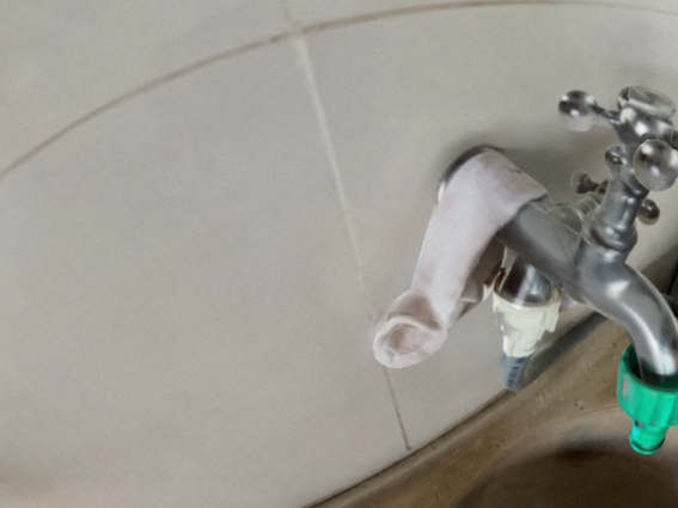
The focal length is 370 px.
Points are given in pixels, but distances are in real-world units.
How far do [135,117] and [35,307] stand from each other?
0.271ft

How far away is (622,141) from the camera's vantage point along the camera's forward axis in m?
0.076

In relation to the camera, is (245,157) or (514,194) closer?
(245,157)

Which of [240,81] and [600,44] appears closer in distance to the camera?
[240,81]

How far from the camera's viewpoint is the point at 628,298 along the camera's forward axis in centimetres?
9.0

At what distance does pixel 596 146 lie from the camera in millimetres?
200

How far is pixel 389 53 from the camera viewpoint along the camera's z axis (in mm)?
121

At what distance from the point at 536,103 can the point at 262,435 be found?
0.239m

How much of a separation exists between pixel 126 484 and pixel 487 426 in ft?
1.040

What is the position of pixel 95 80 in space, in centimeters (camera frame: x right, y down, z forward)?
(-7.4, -5.3, 8.7)

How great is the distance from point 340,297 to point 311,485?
0.623ft

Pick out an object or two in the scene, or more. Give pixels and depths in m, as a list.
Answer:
- grey hose [514,378]: 0.188 m
- silver tap handle [648,130]: 0.067 m
- white cloth [457,242]: 0.149 m

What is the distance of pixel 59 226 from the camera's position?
0.102 m

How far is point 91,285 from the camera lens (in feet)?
0.381

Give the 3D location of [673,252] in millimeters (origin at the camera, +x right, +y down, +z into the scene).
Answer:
(559, -8, 439)

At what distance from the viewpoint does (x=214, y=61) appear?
10.0 cm

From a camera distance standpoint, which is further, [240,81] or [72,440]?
[72,440]

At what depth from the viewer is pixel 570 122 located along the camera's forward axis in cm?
8.1
